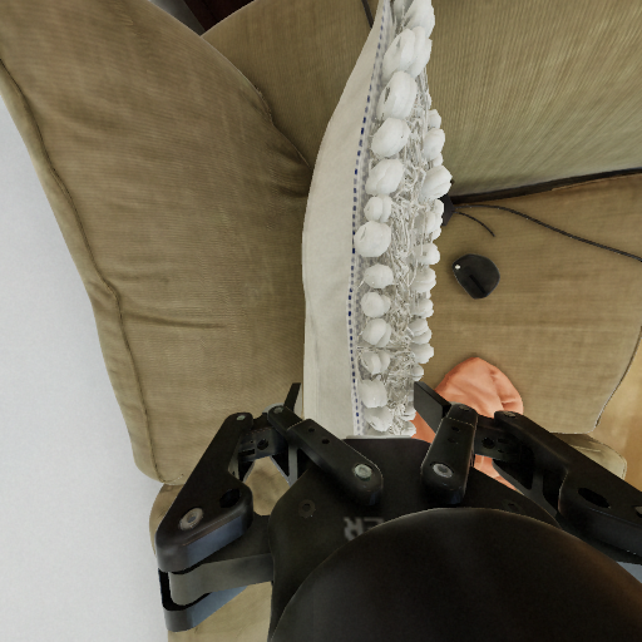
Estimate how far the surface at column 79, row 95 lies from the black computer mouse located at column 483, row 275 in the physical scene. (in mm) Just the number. 650
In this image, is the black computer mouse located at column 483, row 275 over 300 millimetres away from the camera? Yes
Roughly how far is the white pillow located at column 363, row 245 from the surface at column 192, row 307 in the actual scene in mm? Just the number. 270
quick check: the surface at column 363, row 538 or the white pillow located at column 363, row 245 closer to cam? surface at column 363, row 538
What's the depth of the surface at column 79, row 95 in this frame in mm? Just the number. 204
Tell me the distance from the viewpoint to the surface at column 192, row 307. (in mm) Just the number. 278
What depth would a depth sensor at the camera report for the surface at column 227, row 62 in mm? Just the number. 247
